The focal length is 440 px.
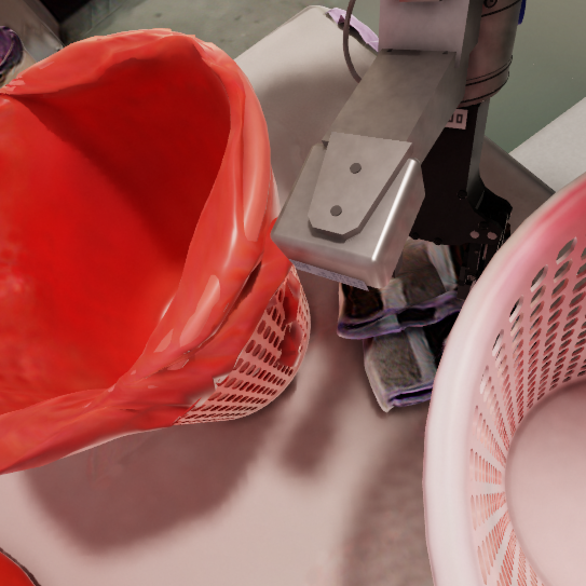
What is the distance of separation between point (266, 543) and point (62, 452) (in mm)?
267

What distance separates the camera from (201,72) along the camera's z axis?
0.29 m

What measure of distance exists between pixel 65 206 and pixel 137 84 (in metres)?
0.14

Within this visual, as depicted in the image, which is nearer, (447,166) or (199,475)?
(447,166)

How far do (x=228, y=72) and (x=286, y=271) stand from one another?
12.3 cm

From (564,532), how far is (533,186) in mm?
322

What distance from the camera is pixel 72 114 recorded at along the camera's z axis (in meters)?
0.36

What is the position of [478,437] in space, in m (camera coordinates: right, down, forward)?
(0.081, 0.063, 0.192)

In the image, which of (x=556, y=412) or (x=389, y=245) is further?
(x=556, y=412)

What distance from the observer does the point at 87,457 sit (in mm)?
501

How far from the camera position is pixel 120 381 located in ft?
0.68

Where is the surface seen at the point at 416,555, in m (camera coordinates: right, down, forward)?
(0.103, 0.219, 0.368)

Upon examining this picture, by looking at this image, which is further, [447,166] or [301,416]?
[301,416]

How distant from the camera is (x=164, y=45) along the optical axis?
0.967ft

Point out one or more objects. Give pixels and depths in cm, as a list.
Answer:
- pink basket (517, 498): 35.8 cm

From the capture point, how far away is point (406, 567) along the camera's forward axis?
1.204ft

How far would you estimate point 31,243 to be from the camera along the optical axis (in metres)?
0.39

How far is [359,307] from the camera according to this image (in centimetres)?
40.6
